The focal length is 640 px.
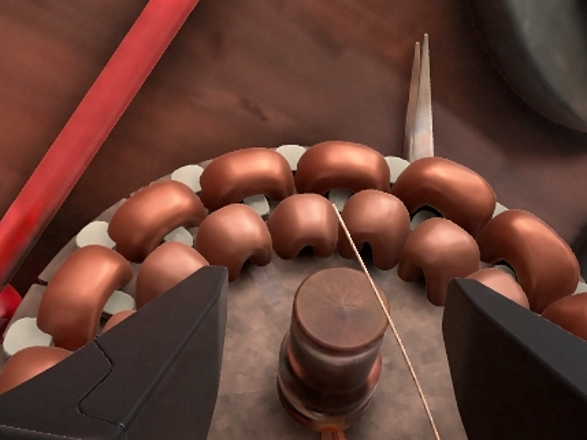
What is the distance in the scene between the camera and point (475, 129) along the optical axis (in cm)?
19.8

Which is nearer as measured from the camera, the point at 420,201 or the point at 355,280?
the point at 355,280

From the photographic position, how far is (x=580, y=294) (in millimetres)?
132

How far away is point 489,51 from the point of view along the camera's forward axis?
0.188 meters

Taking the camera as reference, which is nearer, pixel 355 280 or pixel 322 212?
pixel 355 280

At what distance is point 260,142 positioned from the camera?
0.170 meters

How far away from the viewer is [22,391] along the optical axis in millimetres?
63

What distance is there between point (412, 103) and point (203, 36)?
0.210 feet

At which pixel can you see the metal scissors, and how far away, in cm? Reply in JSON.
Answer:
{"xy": [418, 149], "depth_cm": 18.5}

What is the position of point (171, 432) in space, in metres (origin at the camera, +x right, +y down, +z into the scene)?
(-0.014, 0.024, 0.075)

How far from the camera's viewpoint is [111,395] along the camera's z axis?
2.49 inches

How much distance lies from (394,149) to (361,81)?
0.024m

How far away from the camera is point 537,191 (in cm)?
21.8

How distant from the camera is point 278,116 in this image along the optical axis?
0.170 meters

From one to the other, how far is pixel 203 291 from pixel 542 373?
46 millimetres

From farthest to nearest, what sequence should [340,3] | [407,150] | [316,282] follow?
[407,150]
[340,3]
[316,282]

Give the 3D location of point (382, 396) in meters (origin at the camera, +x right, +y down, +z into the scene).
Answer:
(0.017, 0.033, 0.123)

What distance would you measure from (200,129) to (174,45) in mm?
22
